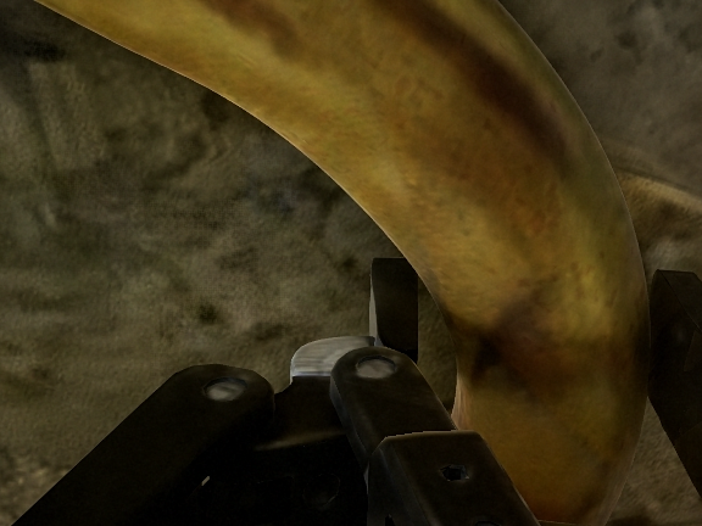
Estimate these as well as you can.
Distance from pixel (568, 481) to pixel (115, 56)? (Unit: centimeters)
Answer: Looks like 10.1cm.
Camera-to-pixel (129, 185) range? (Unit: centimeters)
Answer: About 16.6cm from the camera.
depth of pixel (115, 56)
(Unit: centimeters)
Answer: Its depth is about 15.6cm.
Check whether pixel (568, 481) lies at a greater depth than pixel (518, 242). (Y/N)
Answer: Y
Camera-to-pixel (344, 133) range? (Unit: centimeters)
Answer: Depth: 13.3cm.
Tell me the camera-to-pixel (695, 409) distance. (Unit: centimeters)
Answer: Maybe 14.7cm.
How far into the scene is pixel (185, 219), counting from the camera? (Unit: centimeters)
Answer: About 17.1cm.
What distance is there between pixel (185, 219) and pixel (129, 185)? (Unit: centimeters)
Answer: approx 1.1cm
